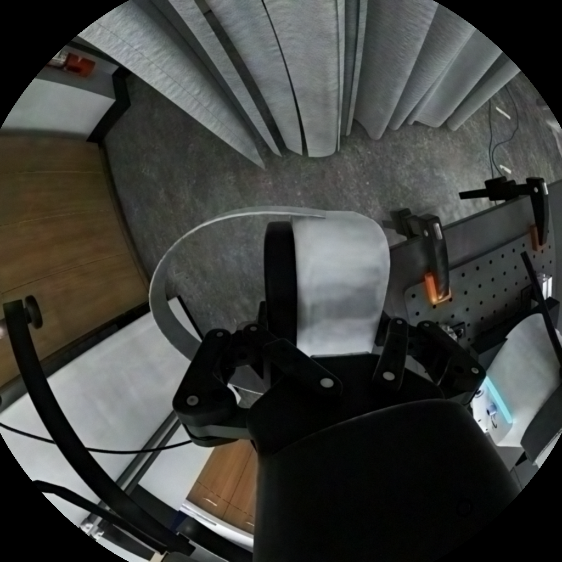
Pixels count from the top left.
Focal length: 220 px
Operator: How far away from the viewer does the headset near <305, 286> sit? [cm]
Robot: 11.7
Operator: How far are pixel <278, 281> and the headset near <305, 286> from each other? [cm]
Robot: 1.5
Operator: Pixel <113, 354> to pixel <487, 166>, how far? [cm]
Robot: 198.0
Operator: Is pixel <487, 166> further away from the camera than pixel <211, 444>? Answer yes or no.
Robot: yes
Operator: Which of the two, pixel <113, 354> or pixel <278, 281>, is further from the camera?
Robot: pixel <113, 354>
